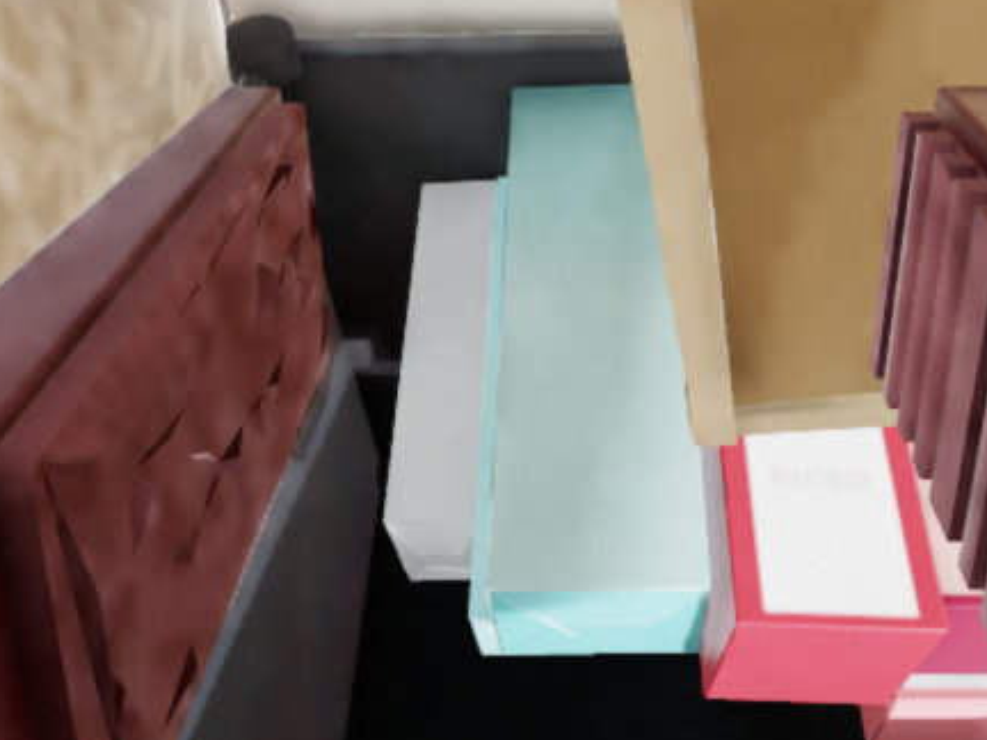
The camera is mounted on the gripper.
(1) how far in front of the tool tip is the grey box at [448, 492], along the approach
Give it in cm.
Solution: 22.1 centimeters
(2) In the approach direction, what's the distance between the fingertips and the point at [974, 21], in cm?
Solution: 13.0 centimeters
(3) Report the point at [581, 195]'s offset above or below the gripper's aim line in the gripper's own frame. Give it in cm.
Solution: 11.3 centimeters down
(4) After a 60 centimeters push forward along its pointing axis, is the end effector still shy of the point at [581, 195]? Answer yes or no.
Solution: no
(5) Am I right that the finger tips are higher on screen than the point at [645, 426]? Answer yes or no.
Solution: yes
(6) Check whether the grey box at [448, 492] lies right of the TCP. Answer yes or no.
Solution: no
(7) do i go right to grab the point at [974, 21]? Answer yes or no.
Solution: yes
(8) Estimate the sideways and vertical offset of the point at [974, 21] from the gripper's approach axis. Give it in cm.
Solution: 7.0 centimeters right, 1.6 centimeters down
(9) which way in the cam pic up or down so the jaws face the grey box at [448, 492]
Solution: down
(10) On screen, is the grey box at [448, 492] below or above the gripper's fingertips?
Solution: below
